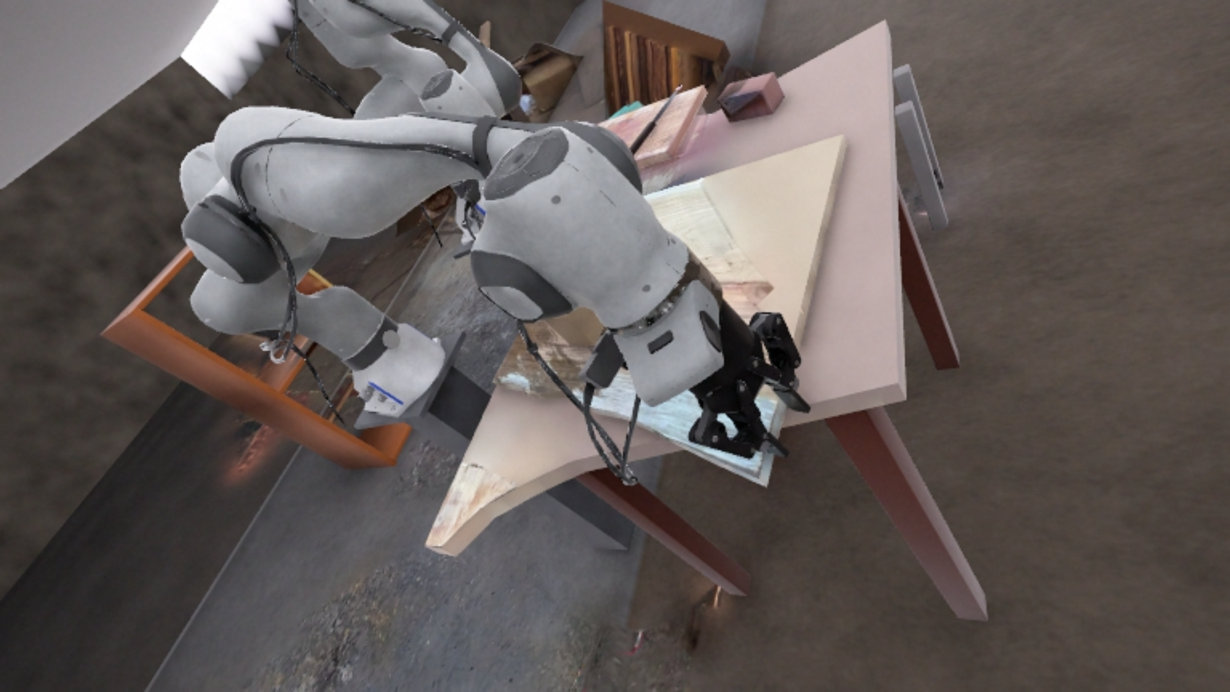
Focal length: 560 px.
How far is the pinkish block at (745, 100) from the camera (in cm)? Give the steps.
True size ≈ 10.3 cm
Edge pixels: (721, 107), (781, 90)
Size in pixels = √((781 − 721)² + (107 − 90)²) = 62 px
Distance = focal length × true size / size in pixels = 560 × 10.3 / 62 = 93.0 cm
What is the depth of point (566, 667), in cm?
143.2
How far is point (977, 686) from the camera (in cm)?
100.4
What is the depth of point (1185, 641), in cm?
89.2
